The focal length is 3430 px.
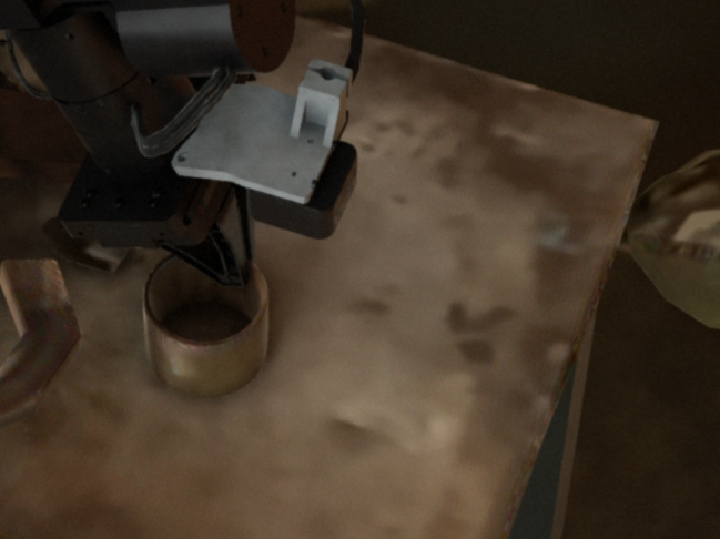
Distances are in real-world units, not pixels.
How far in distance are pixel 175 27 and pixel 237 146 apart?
0.089 metres

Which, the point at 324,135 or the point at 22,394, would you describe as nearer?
the point at 22,394

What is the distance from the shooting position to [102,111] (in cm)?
154.2

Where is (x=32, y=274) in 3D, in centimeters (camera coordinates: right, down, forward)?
(-13.8, 0.2, 144.7)

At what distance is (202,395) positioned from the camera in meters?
1.655

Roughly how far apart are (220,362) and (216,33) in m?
0.215

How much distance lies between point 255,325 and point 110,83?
15.9 cm

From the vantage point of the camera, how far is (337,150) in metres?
1.561

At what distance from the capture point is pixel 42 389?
4.649 feet

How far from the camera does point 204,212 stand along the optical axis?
61.86 inches

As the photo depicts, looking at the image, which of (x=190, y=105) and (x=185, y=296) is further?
(x=185, y=296)

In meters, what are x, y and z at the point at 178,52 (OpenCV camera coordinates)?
(-0.079, -0.094, 1.489)

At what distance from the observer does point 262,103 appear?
1.566 meters

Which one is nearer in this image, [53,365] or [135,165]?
[53,365]

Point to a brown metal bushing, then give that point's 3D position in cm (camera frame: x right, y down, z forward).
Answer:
(202,364), at (-7.5, 4.5, 163.2)

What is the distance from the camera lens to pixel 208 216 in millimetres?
1574

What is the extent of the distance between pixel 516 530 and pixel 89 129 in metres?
0.566

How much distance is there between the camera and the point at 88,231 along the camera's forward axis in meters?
1.580
